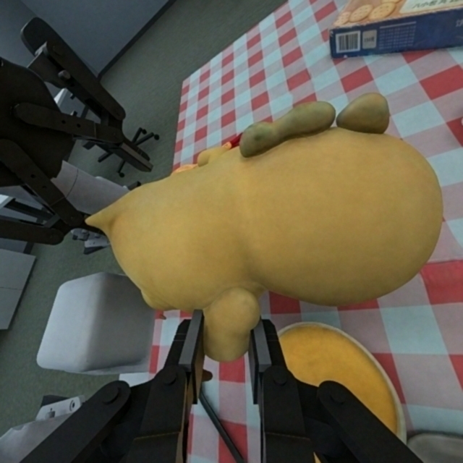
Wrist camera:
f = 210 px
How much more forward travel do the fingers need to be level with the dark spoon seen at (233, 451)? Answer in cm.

6.4

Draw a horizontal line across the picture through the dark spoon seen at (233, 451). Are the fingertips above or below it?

above

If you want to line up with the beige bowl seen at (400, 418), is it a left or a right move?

right

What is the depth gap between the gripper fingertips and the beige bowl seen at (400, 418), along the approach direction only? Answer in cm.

1.0

